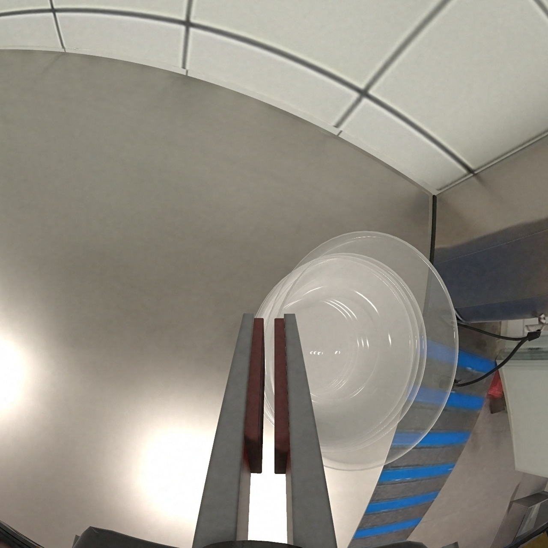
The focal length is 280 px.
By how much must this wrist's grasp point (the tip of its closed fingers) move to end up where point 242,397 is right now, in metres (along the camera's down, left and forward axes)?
(0.004, 0.006, -0.034)

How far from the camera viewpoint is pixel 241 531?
0.038 meters

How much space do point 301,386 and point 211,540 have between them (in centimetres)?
4.0

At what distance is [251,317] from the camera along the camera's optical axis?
8.6 centimetres

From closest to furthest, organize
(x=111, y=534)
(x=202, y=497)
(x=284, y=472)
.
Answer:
(x=111, y=534) → (x=202, y=497) → (x=284, y=472)

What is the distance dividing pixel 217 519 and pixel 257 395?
0.099 feet

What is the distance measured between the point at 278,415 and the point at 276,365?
1.5 cm

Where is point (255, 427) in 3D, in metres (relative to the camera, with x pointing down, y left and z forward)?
(0.032, 0.004, 0.053)

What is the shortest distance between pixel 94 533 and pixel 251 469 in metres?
0.061

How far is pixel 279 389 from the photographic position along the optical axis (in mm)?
62

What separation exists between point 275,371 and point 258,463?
0.024 m

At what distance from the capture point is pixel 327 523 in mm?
34

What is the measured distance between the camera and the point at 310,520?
0.034 metres

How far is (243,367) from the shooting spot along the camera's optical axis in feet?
0.221

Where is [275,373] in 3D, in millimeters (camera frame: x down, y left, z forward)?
(25, 0, 67)

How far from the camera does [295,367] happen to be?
0.068 metres

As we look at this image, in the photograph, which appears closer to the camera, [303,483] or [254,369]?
[303,483]

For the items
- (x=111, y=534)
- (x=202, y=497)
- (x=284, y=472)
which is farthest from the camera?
(x=284, y=472)

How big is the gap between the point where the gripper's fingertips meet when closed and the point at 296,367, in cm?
2.6

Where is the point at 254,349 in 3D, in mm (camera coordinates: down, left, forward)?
(20, 5, 74)

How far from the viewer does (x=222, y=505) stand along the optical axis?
3.7 cm

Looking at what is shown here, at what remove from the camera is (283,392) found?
0.201 feet

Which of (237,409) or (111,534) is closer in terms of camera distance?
(111,534)

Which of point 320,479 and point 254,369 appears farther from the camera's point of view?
point 254,369
